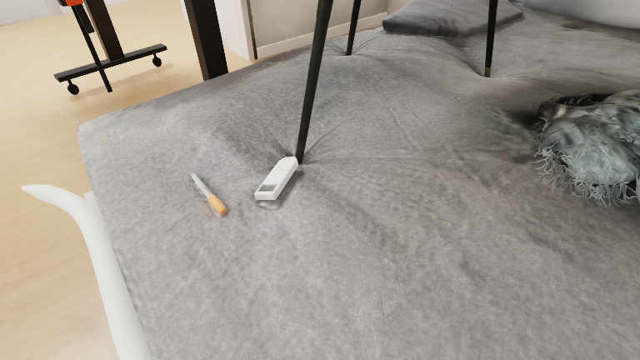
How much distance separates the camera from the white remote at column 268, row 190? 27.8 inches
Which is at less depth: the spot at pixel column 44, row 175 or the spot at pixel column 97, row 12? The spot at pixel column 44, row 175
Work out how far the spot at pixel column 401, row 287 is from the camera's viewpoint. 21.8 inches
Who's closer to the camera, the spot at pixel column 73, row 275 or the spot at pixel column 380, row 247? The spot at pixel column 380, row 247
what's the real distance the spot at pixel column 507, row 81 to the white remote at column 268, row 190 30.8 inches
